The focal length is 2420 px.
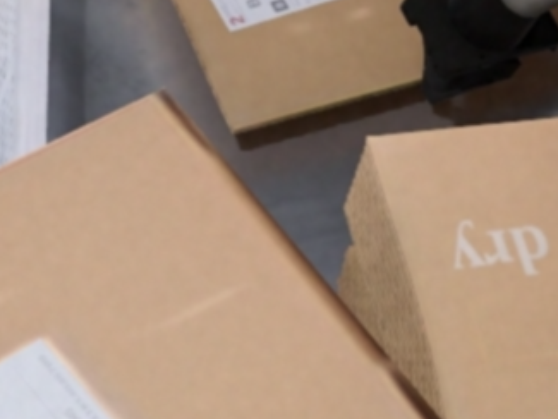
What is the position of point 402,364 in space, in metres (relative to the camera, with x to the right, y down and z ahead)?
(0.072, 0.090, 1.408)

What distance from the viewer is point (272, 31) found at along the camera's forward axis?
1.735 m

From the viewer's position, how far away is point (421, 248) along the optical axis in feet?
4.582

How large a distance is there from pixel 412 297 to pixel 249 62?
37.8cm

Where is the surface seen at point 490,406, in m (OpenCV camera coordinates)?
(0.117, 0.109, 1.338)

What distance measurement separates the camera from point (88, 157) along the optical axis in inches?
50.05

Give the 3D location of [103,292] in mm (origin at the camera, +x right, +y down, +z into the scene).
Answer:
(-89, 42, 1222)

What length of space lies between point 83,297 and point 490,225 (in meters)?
0.295

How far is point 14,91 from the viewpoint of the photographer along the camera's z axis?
159.0 cm

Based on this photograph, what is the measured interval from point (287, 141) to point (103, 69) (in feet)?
0.472

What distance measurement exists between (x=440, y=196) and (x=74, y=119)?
38.6 centimetres

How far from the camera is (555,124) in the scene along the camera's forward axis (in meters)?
1.460

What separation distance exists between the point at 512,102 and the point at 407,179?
0.371 metres

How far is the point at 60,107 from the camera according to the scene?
172.2 centimetres

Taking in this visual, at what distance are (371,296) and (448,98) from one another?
306 millimetres

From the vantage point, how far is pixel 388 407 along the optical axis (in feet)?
3.948

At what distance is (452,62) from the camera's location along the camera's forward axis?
1.628 meters

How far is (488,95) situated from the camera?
178.0cm
